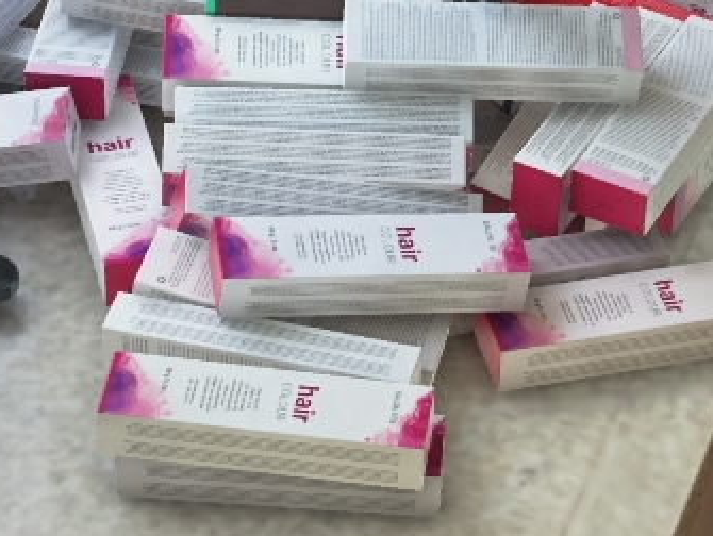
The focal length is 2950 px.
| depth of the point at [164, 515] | 1.49 m |
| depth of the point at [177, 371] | 1.49 m |
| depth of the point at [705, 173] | 1.68 m |
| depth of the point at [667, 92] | 1.64 m |
